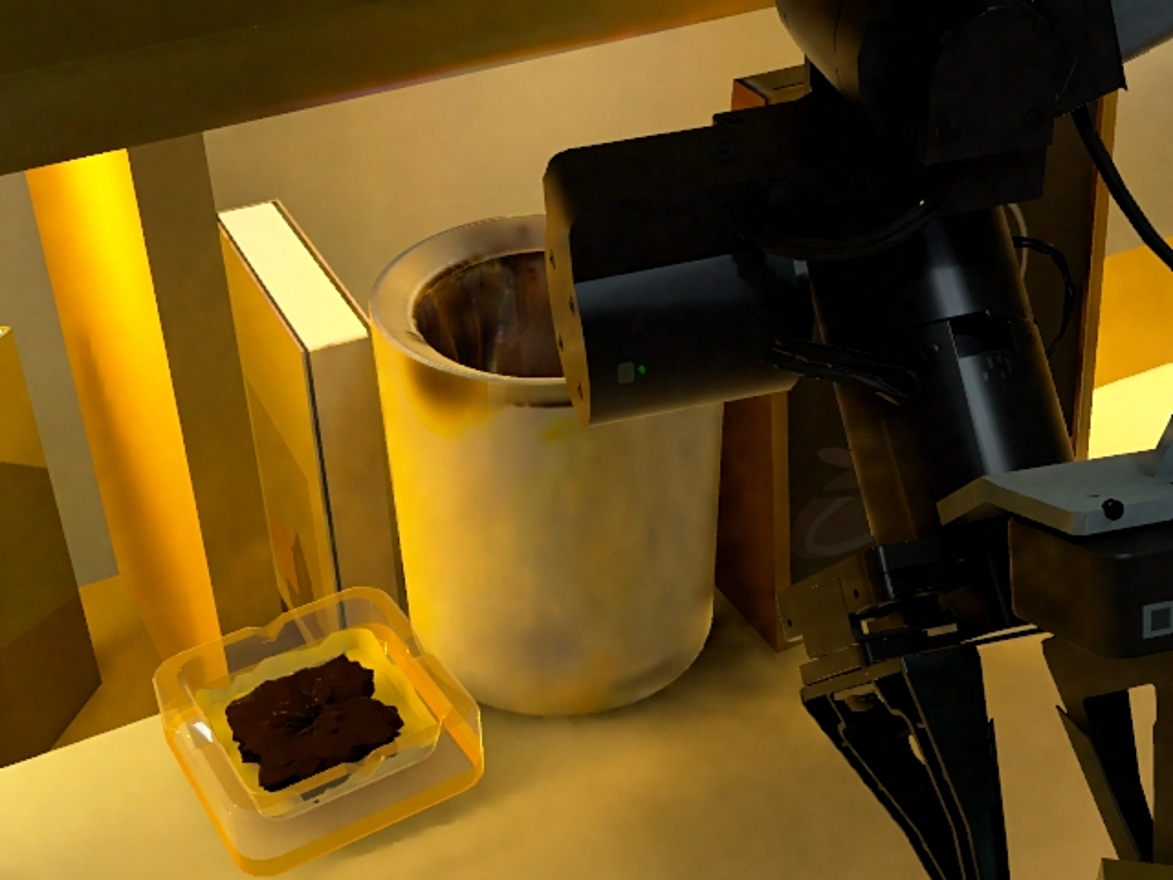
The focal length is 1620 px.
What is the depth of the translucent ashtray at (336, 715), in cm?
58.6
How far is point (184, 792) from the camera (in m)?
0.61
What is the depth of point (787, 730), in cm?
62.8
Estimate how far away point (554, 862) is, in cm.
57.6
